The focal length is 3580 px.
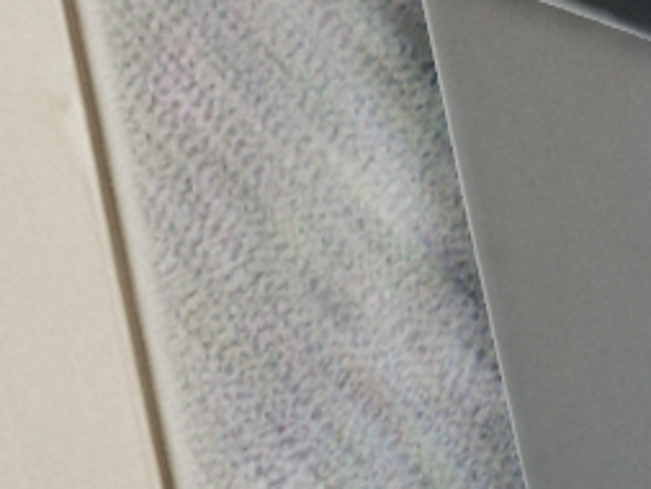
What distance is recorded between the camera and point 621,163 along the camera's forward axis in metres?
0.67

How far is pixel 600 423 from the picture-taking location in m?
0.71

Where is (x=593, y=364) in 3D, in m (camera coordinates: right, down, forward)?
(0.053, 0.024, 0.705)

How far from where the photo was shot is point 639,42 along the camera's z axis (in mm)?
643

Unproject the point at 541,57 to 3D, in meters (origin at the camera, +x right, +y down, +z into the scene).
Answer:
(0.041, -0.035, 0.670)

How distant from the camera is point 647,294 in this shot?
678 millimetres

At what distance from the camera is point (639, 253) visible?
2.211 ft

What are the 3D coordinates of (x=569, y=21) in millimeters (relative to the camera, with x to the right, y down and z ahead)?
(45, -41, 657)

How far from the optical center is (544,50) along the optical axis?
669 mm

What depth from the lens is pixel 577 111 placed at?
2.195 feet

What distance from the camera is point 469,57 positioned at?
0.69m

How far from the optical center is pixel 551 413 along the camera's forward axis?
2.382ft
